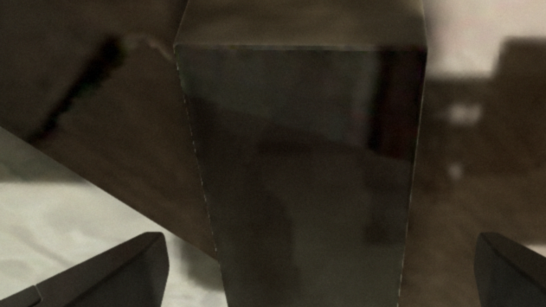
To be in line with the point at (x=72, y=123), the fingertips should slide 54 mm to the left.
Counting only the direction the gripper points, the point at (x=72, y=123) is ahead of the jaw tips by 12 mm.
